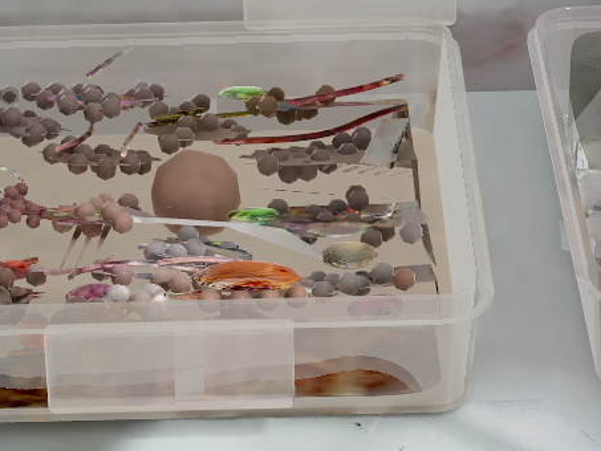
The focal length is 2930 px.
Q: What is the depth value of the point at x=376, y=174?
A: about 78.5 centimeters
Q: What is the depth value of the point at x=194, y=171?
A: about 76.9 centimeters
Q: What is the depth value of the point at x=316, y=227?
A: about 76.3 centimeters
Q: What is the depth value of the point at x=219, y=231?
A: about 77.8 centimeters
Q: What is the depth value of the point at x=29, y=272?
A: about 73.8 centimeters
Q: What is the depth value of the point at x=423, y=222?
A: about 75.7 centimeters
